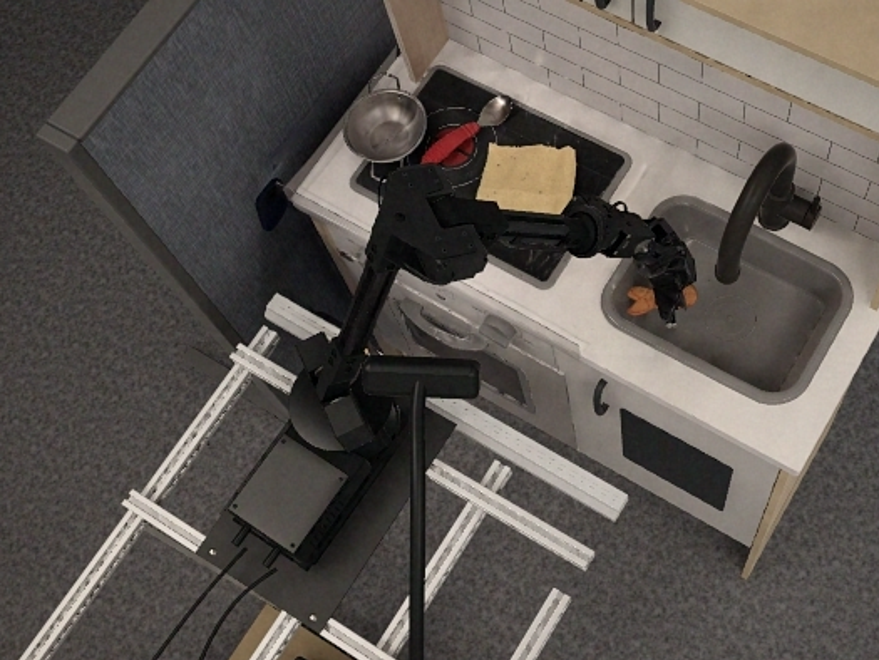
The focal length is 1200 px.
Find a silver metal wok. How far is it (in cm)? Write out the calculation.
Location: (372, 118)
Edge pixels: (353, 153), (414, 95)
Span in pixels = √((414 − 353)² + (153 − 95)²) = 84 px
True span ≈ 10.1 cm
Depth = focal length × true span ÷ span in pixels = 1200 × 10.1 ÷ 84 = 144.3 cm
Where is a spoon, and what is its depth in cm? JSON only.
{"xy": [489, 118], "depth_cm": 142.4}
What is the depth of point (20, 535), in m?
1.958
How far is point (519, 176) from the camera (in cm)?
138.5
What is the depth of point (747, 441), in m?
1.255
